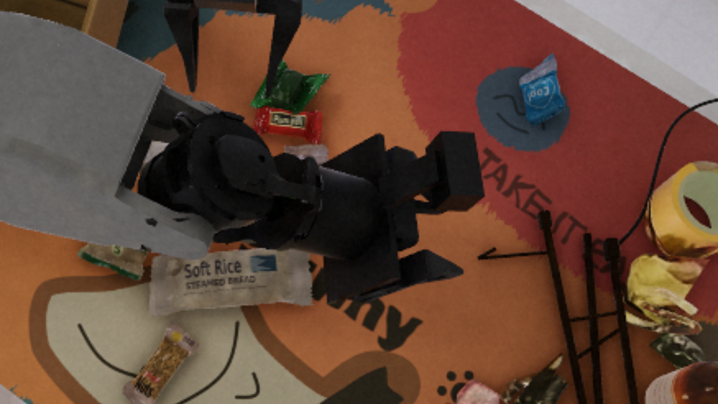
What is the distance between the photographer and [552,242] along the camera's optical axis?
0.770 meters

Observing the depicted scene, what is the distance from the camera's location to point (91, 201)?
45.4 cm

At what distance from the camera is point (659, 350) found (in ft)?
2.472

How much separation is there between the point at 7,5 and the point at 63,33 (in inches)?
14.36

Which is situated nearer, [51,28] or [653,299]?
[51,28]

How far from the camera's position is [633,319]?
29.46 inches

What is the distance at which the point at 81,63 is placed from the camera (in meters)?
0.467

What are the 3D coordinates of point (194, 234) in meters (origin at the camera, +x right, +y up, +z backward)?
(-0.091, -0.018, -0.467)

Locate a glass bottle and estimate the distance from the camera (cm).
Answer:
[699, 398], 67.0 cm

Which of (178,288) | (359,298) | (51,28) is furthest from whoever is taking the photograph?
(178,288)

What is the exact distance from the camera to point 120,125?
46.1cm

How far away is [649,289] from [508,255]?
0.388 feet

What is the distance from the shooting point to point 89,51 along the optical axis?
47.3cm

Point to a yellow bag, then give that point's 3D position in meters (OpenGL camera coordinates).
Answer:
(669, 278), at (0.263, -0.066, -0.751)

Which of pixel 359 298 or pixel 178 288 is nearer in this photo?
pixel 359 298

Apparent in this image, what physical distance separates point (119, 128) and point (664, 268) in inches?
19.52

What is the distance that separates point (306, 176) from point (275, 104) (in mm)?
281

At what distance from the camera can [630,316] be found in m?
0.751

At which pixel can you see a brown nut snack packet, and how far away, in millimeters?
(165, 358), 671 millimeters

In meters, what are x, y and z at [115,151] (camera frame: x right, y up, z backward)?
(-0.131, 0.027, -0.452)
